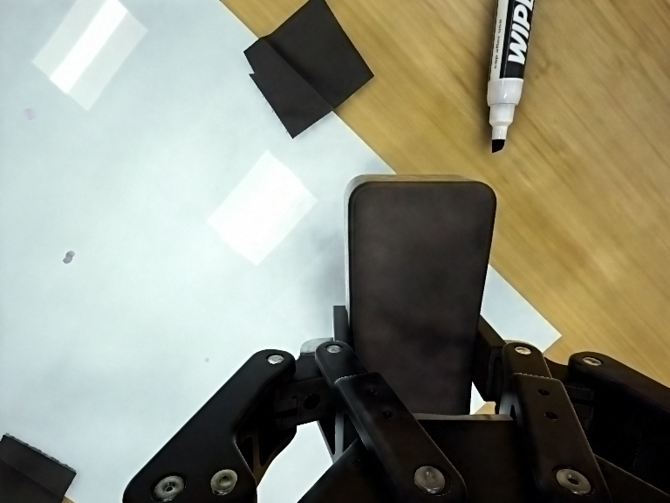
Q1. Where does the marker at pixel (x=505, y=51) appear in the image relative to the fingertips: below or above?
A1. above

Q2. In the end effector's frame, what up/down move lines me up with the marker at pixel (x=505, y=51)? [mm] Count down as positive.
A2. -122

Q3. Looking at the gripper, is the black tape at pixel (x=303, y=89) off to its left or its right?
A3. left

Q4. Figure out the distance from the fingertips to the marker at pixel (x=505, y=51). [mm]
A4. 141

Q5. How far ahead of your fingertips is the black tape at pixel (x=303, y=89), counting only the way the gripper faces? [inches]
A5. 2.1

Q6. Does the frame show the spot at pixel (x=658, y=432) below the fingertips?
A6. yes

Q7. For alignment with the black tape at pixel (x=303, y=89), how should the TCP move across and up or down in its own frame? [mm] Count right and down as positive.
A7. (-46, -106)

